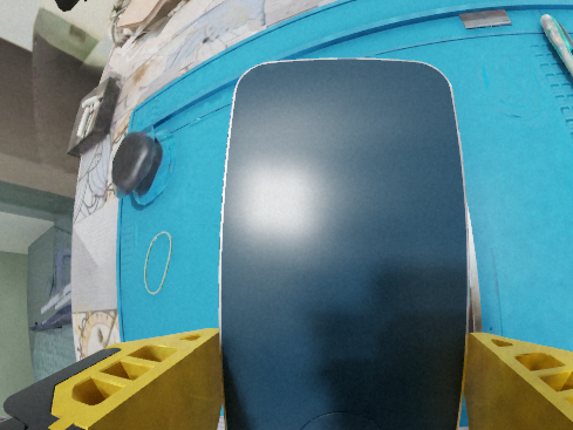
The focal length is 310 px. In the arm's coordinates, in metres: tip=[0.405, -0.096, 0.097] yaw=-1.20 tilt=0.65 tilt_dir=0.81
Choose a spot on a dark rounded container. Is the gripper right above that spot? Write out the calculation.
Dark rounded container: pixel (142, 173)
Where the gripper would land: (381, 327)
Gap right in the picture ≈ -0.175 m
Gap up in the picture ≈ 0.099 m
Picture right, in the arm's axes = (cos(yaw), sin(yaw)) = (cos(-1.20), sin(-1.20)) = (0.362, -0.932)
Picture up, in the arm's axes = (-sin(yaw), cos(yaw)) = (0.932, 0.362)
Move = gap right * picture right + gap up * picture up = -0.175 * (0.362, -0.932) + 0.099 * (0.932, 0.362) = (0.029, 0.199) m
New position = tip + move = (0.405, -0.096) + (0.029, 0.199) = (0.434, 0.103) m
Distance to move = sqrt(0.029^2 + 0.199^2) = 0.201 m
Lined up (within 0.02 m)? 0.201 >= 0.02, so no
